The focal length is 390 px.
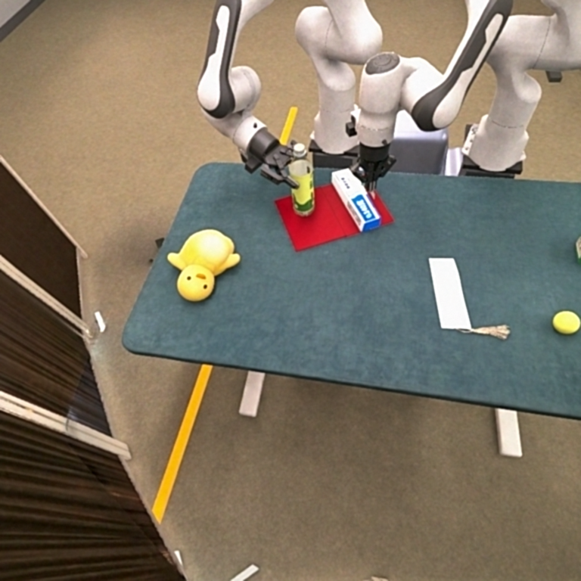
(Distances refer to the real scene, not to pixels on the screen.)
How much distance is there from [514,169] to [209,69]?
3.041 feet

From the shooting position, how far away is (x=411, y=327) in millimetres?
956

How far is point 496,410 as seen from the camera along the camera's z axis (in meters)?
1.509

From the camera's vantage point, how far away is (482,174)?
3.999ft

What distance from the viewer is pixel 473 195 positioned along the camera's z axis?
116.6 cm

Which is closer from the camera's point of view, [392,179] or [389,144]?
[389,144]

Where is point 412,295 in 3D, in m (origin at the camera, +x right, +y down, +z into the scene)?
(0.314, 0.013, 1.004)

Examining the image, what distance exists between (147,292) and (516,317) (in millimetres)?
956

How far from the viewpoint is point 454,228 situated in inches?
43.59

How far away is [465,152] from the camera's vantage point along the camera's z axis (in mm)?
1240

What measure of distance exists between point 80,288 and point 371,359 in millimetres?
1579

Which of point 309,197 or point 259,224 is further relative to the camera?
point 259,224

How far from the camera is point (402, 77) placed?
0.821 metres

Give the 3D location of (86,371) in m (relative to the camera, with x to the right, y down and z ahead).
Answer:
(-0.838, 0.331, 1.604)

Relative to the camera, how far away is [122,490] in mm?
1290

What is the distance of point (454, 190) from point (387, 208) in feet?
0.702

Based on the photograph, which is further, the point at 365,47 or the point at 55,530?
the point at 365,47
